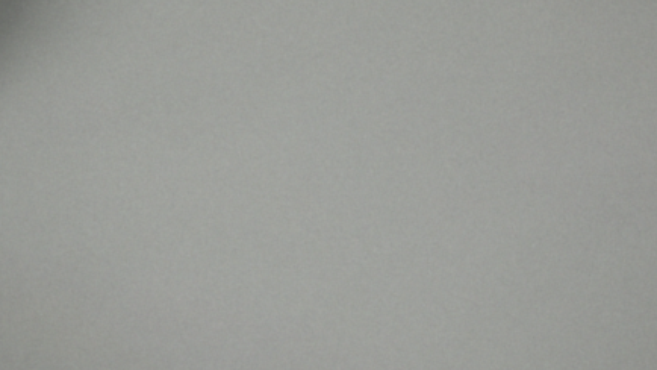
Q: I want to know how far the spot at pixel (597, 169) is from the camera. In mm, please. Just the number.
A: 578
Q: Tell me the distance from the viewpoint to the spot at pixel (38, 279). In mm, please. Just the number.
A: 542
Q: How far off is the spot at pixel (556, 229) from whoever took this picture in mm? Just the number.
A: 566
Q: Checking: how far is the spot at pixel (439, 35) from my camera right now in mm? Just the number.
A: 598
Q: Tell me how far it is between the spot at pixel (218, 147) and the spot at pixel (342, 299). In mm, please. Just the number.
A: 39
